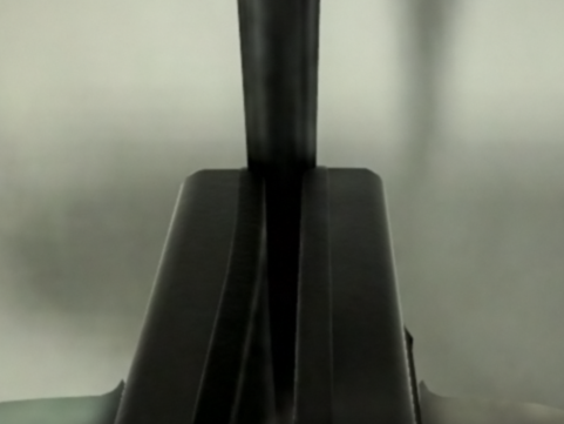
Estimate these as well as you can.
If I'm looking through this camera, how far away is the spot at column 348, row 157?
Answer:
roughly 6.9 inches
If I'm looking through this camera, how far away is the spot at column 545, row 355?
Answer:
roughly 7.6 inches
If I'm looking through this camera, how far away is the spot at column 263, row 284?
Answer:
roughly 2.9 inches
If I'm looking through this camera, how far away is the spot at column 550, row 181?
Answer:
roughly 6.9 inches
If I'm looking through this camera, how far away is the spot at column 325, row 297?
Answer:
roughly 2.5 inches
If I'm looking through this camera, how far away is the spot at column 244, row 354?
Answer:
roughly 2.4 inches
